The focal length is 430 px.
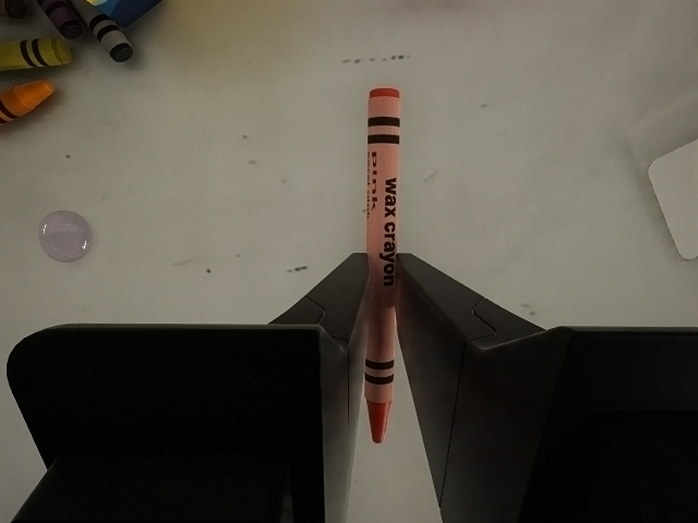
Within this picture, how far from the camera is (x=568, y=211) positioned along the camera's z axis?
16.1cm

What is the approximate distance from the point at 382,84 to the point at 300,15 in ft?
0.12

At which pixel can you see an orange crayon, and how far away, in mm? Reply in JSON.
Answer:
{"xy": [9, 107], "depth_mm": 148}

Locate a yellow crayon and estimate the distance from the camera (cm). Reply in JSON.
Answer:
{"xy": [38, 52], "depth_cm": 14.5}

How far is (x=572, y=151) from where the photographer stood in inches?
6.21

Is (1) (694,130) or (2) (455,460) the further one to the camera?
(1) (694,130)

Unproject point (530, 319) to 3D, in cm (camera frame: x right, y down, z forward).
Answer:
(7.2, 2.3, 16.9)

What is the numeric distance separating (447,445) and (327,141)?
0.383 feet

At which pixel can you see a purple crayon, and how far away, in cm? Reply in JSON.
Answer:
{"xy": [59, 20], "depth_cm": 14.3}

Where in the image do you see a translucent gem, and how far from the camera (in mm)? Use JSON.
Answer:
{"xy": [61, 244], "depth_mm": 154}

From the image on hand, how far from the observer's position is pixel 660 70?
0.15 metres

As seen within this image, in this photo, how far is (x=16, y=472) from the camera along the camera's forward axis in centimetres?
18.1

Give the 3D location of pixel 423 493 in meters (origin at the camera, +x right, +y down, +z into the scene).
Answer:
(0.032, 0.099, 0.182)

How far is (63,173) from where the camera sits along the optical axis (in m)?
0.16

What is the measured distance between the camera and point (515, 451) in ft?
0.16

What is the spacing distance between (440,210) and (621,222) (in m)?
0.07

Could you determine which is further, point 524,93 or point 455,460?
point 524,93

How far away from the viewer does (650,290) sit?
0.17m

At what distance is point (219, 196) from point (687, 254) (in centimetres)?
17.8

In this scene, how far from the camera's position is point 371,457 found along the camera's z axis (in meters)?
0.18
